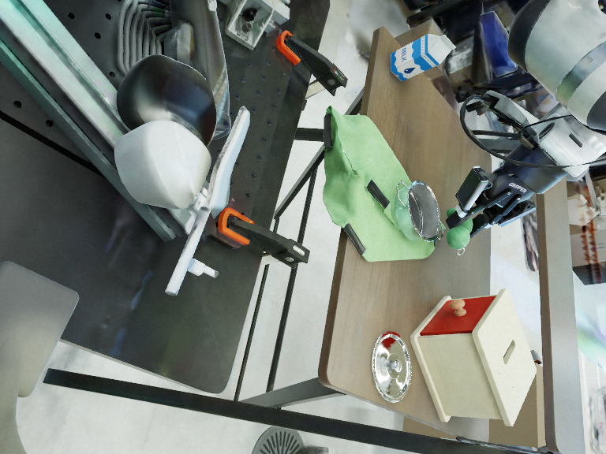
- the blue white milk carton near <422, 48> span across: 0.052 meters
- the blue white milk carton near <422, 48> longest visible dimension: 0.107 meters
